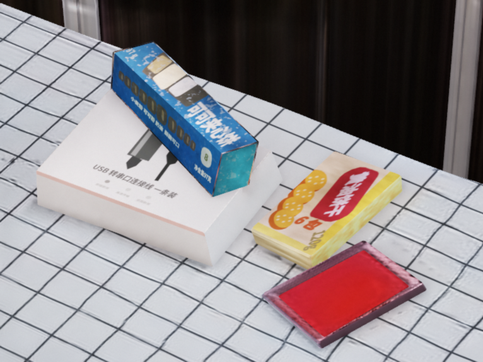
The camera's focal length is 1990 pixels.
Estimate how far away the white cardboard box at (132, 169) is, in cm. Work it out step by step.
Actual size ≈ 21.7 cm
Endpoints: (61, 142), (254, 215)
Apparent size = √((254 − 61)² + (215 − 142)²) = 206 px
Distance from the camera = focal length × actual size / apparent size = 1990 × 21.7 / 206 = 209.6 cm
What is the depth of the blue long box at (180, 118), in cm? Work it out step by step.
Actual size ≈ 7.3 cm
Endpoints: (158, 140), (207, 92)
Apparent size = √((207 − 158)² + (140 − 92)²) = 69 px
Distance from the camera = focal length × actual size / apparent size = 1990 × 7.3 / 69 = 210.5 cm
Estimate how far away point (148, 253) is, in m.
2.03
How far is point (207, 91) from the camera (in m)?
2.23
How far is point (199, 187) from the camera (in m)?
2.04
